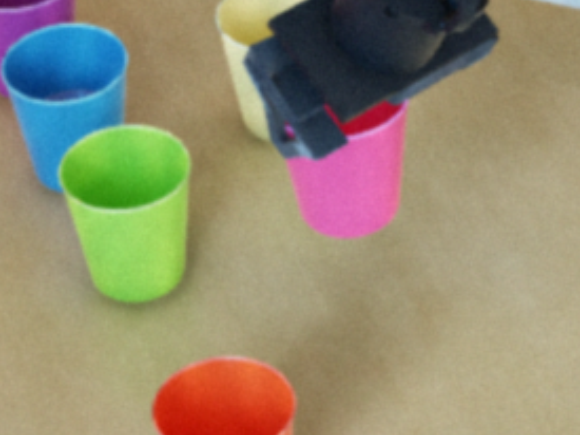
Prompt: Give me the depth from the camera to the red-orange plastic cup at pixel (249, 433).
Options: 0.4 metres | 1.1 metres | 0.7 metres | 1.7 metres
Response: 1.7 metres

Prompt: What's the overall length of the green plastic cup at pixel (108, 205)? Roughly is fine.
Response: 0.1 metres.

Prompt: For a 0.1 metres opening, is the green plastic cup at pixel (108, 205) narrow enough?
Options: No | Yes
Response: Yes

